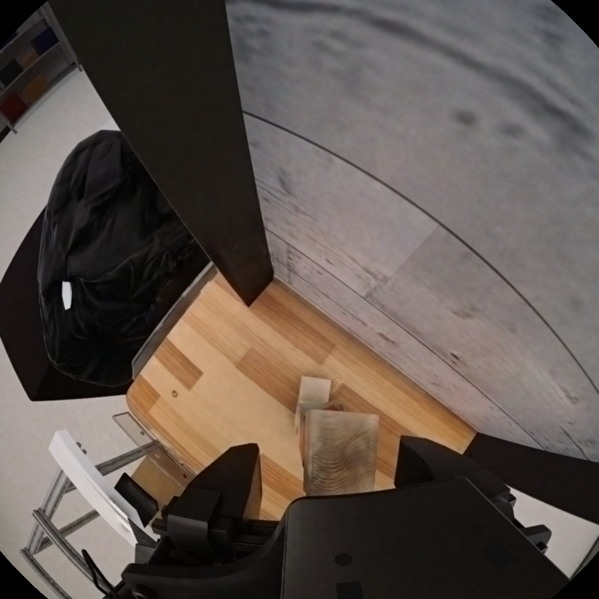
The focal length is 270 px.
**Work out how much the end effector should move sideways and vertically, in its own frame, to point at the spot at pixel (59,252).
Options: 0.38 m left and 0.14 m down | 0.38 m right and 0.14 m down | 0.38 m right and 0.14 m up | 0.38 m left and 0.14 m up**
0.38 m left and 0.14 m up

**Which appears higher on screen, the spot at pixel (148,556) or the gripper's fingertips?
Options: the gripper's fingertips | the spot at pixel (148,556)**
the gripper's fingertips

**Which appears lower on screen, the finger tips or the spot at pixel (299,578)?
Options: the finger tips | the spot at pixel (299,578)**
the spot at pixel (299,578)

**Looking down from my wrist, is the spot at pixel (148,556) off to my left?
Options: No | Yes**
Yes

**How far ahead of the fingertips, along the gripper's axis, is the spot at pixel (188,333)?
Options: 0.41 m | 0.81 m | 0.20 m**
0.20 m

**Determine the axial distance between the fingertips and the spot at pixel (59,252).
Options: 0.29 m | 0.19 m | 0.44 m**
0.19 m

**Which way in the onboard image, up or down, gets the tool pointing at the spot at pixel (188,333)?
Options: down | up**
up

